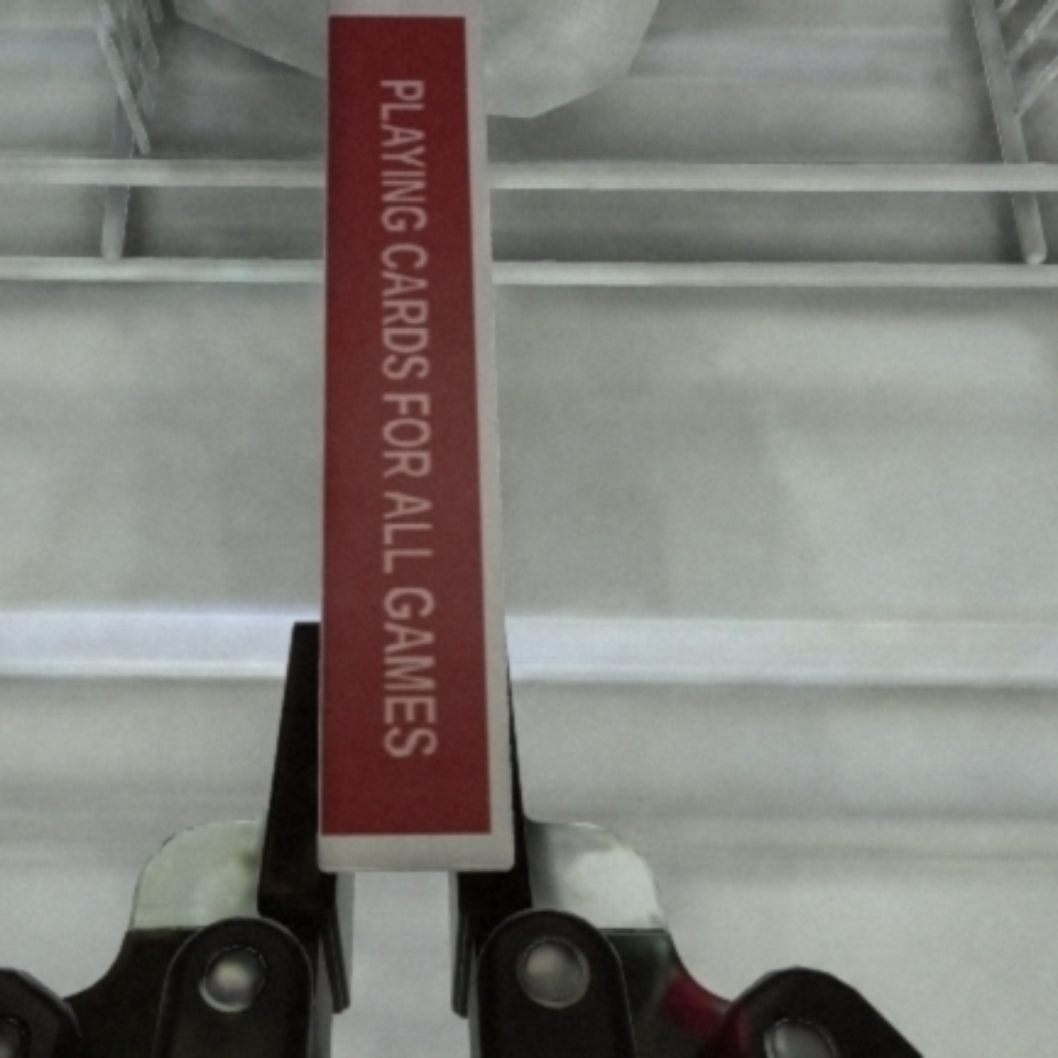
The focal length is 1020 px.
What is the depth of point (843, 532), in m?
0.20
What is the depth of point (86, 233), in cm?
22.4
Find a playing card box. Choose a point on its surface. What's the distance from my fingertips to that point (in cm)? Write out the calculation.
Where the fingertips would meet: pixel (397, 673), depth ~ 12.5 cm
Playing card box: pixel (427, 733), depth ~ 8.8 cm
Forward = object depth - fingertip depth = 8.8 - 12.5 = -3.7 cm
Right of the fingertips ~ 0.3 cm
Down from the fingertips ~ 0.0 cm
Straight-line distance = sqrt(forward**2 + right**2 + down**2) = sqrt((-3.7)**2 + 0.3**2 + 0.0**2) = 3.7 cm
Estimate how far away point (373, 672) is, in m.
0.09
